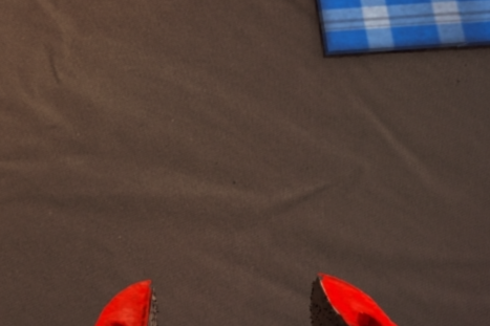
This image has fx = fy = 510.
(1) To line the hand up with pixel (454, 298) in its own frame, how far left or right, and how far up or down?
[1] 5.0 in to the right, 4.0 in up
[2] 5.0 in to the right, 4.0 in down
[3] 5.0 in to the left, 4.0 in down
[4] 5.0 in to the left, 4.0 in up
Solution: [2]
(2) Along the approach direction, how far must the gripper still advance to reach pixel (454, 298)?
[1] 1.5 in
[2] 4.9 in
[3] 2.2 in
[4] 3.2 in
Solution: [2]
